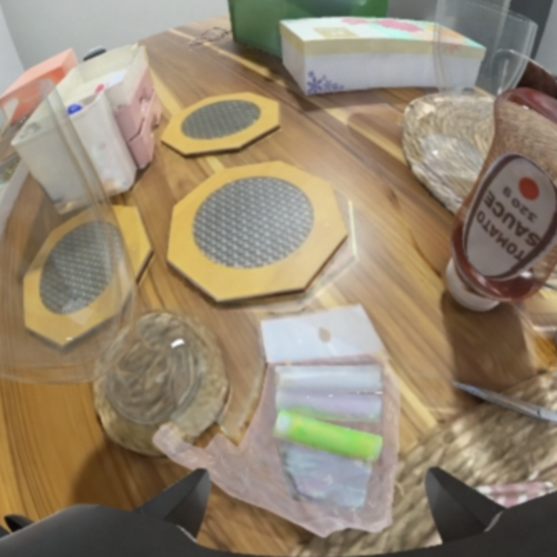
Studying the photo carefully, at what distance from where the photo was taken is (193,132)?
12.44 inches

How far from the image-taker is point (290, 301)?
20.3 centimetres

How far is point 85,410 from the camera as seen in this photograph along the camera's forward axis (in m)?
0.173

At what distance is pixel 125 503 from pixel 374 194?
0.291 metres

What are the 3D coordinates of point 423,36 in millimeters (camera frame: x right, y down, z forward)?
(190, -334, 306)

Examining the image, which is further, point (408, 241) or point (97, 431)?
point (408, 241)

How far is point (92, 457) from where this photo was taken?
0.511ft

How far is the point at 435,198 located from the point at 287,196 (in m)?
0.127

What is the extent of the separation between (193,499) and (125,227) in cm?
22.2

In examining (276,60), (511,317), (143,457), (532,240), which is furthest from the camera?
(276,60)

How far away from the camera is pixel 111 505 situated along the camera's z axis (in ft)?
0.458

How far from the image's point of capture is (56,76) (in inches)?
16.49

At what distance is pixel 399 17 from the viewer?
3.898 feet

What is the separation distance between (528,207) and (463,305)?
0.313ft

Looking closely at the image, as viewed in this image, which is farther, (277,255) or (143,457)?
(277,255)

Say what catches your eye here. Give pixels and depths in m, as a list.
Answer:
- octagonal coaster [220, 236]: 0.230 m
- floral gift box [365, 75]: 0.339 m
- sauce bottle [556, 176]: 0.083 m
- translucent pink bag [323, 441]: 0.134 m

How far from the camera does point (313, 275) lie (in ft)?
0.673

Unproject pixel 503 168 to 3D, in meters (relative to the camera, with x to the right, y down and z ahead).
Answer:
(0.103, -0.051, 0.111)
